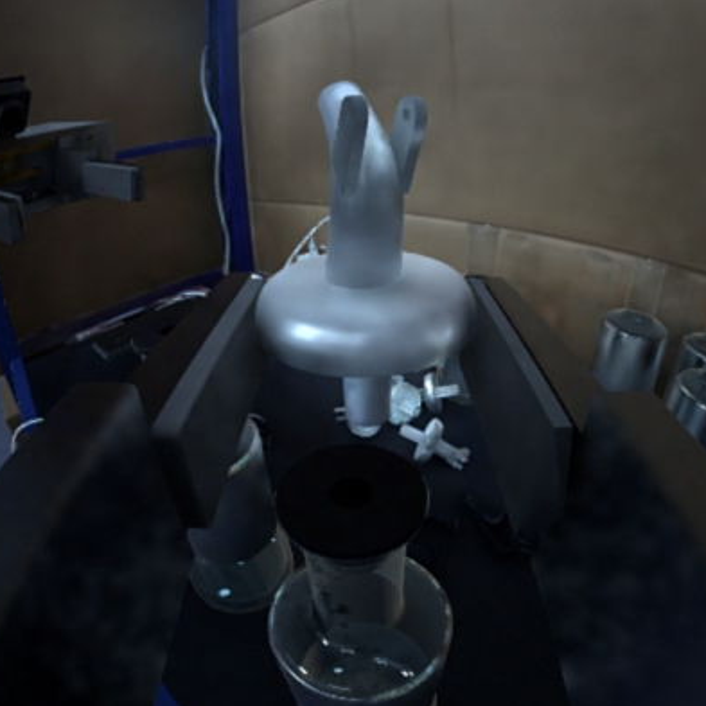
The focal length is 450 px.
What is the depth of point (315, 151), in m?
0.544
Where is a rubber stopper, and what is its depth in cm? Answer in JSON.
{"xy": [347, 502], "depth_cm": 10.1}
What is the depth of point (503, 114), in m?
0.353
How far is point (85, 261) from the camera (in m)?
0.565
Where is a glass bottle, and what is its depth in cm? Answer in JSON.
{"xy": [372, 624], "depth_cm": 10.3}
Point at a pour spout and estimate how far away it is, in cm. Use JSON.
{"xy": [383, 327], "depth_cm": 5.6}
